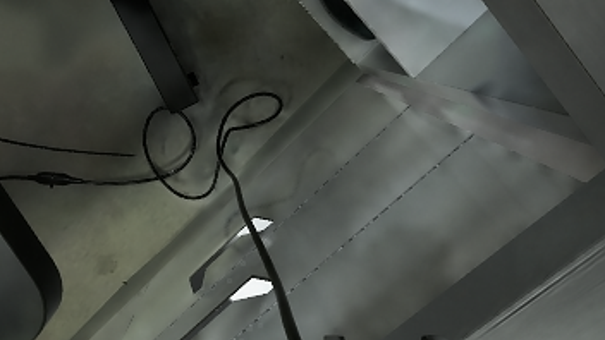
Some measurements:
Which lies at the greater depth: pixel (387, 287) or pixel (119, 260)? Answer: Pixel (119, 260).
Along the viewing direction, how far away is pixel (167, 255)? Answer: 1169 mm.
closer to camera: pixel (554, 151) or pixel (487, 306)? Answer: Pixel (487, 306).
